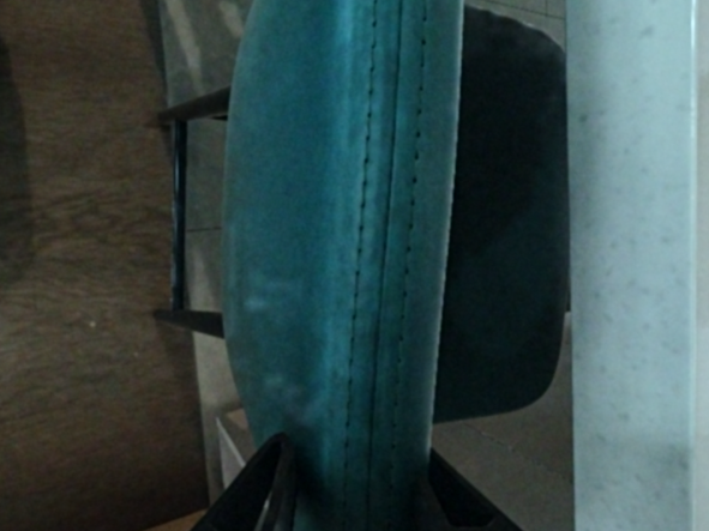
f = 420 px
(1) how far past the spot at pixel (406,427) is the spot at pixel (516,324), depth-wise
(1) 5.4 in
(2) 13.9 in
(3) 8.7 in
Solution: 2
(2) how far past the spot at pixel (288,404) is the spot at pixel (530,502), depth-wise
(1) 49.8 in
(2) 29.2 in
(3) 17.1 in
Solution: 3
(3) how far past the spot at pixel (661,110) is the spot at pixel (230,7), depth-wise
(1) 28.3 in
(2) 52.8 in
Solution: 1
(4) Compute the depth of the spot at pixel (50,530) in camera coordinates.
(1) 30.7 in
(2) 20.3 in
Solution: 1
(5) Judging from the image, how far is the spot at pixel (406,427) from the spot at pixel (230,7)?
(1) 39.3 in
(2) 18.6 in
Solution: 1
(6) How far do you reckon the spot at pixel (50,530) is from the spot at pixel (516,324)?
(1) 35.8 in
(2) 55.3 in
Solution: 1
